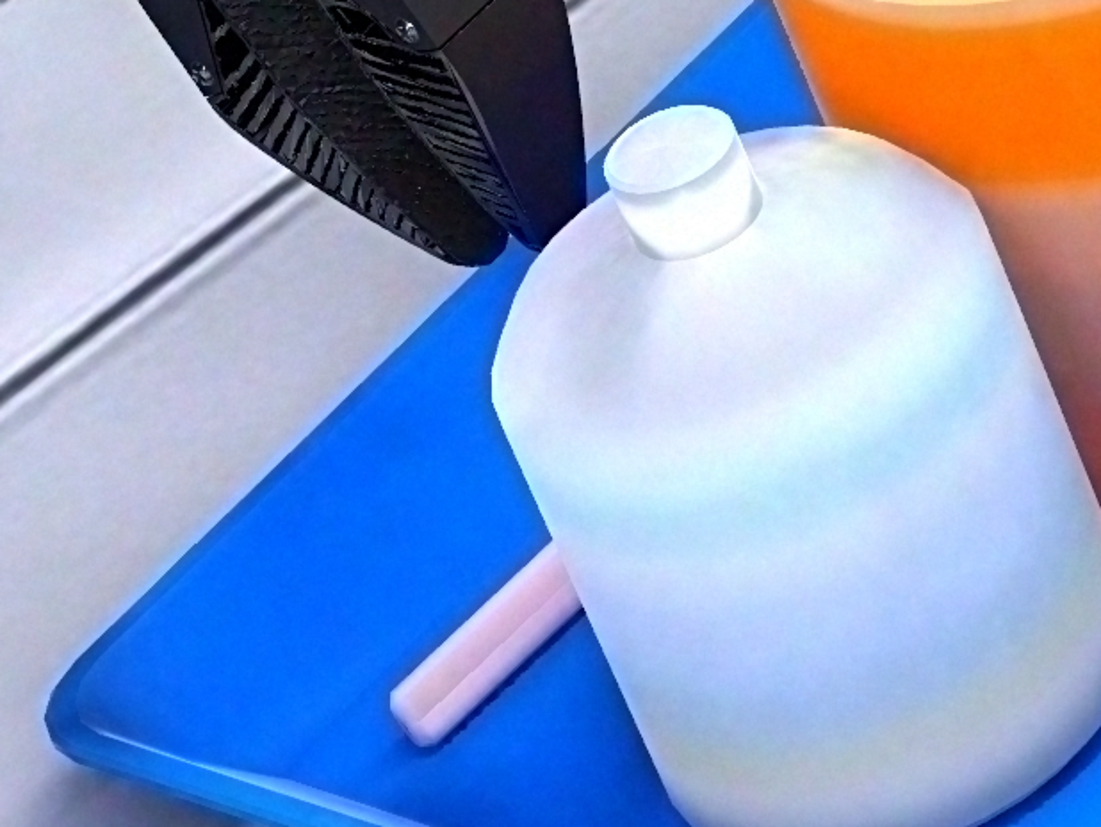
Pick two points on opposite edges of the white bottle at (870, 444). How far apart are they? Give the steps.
Actual span ≈ 8.3 cm
Edges: (572, 579), (1043, 367)
Apparent span = √((1043 − 572)² + (579 − 367)²) = 517 px
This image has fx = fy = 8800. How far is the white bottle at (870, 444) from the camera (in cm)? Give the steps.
Depth = focal length × actual span ÷ apparent span = 8800 × 8.3 ÷ 517 = 141.3 cm
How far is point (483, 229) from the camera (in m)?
1.527
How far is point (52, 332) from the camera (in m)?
1.642
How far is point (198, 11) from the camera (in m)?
1.511
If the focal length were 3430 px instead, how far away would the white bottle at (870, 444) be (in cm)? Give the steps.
Depth = focal length × actual span ÷ apparent span = 3430 × 8.3 ÷ 517 = 55.1 cm
